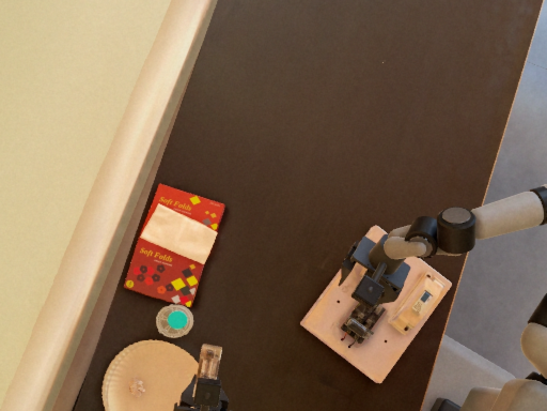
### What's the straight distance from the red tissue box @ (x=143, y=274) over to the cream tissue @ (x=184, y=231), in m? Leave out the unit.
0.1

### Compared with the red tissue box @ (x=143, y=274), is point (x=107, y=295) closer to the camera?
nope

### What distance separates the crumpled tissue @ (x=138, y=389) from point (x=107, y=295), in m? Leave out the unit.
0.6

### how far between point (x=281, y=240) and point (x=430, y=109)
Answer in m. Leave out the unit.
0.4

